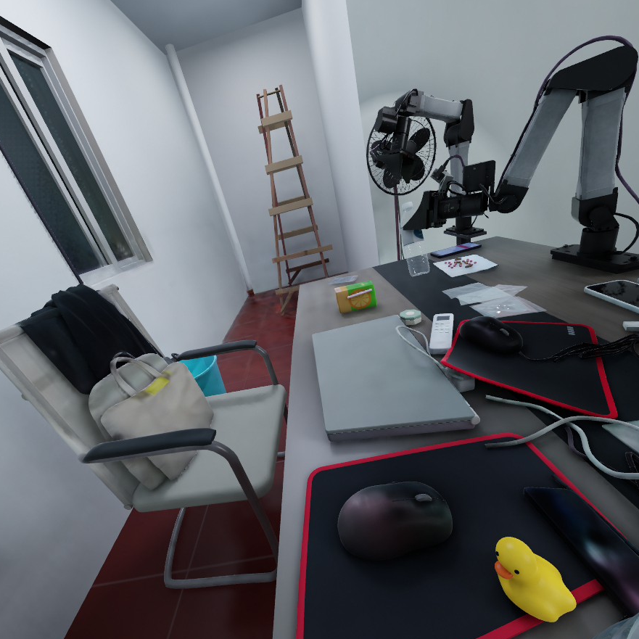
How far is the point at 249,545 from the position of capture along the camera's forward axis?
3.252 ft

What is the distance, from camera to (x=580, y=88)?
62.3cm

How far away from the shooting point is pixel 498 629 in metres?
0.206

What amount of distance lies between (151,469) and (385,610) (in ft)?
2.647

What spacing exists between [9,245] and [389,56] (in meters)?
2.085

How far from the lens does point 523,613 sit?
0.695ft

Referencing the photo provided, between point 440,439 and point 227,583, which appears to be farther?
point 227,583

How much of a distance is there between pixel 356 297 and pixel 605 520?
24.17 inches

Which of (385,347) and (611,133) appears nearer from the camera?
(385,347)

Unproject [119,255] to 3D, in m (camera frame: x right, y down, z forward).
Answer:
(-1.283, -0.390, 1.755)

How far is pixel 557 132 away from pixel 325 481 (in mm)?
2626

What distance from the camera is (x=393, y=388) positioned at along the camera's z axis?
0.443 metres

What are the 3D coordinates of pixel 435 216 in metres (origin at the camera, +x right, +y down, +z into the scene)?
(0.325, -0.285, 0.846)

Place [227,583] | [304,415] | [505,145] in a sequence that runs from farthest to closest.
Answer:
[505,145] > [227,583] > [304,415]

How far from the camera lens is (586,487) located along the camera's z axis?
0.949 feet

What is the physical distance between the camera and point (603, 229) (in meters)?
0.702

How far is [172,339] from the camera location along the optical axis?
1.940 meters

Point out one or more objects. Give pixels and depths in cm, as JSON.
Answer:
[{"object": "empty zip bag", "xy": [508, 304], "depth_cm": 65.5}, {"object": "clear water bottle", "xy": [420, 264], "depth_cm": 91.9}, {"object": "white napkin", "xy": [458, 270], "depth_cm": 92.8}, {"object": "black computer mouse", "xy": [497, 336], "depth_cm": 50.4}]
